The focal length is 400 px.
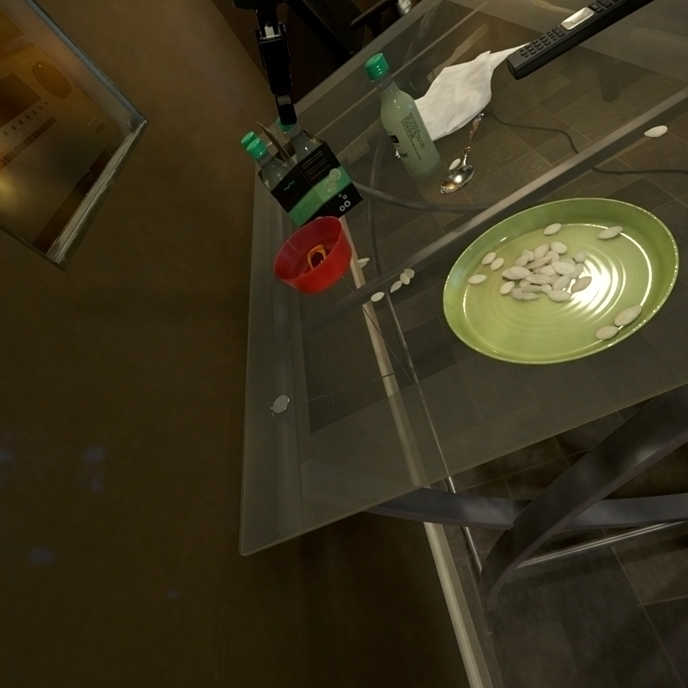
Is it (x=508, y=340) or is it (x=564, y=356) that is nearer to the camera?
(x=564, y=356)

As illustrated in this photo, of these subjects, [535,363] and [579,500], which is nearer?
[535,363]

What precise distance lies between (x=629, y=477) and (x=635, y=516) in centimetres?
33.9

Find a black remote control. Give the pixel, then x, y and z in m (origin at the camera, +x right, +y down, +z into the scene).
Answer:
(582, 31), at (0.323, -0.423, 0.535)

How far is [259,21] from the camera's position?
0.454 metres

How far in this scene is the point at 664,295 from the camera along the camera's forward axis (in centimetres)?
28.9

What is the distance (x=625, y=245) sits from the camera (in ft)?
1.131

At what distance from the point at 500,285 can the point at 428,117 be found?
1.398 ft

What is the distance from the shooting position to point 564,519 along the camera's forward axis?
482 millimetres

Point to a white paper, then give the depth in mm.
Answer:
(451, 91), 665 mm

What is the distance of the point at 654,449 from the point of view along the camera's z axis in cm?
38.2

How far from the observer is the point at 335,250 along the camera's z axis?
526 mm

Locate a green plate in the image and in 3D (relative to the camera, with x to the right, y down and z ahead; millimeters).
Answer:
(574, 328), at (192, -13, 329)

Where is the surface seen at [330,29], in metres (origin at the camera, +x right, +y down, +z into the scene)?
(-0.059, -1.427, 1.794)

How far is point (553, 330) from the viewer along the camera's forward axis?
0.338 m

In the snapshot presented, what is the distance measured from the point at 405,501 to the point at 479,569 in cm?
52.5

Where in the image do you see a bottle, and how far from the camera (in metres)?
[301, 142], 0.582 metres

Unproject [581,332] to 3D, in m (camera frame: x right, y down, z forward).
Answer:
(0.195, -0.010, 0.324)

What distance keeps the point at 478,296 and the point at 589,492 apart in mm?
260

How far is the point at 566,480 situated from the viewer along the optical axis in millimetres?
479

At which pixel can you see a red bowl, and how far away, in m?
[326, 227], 0.598 m

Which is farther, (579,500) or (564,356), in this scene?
(579,500)
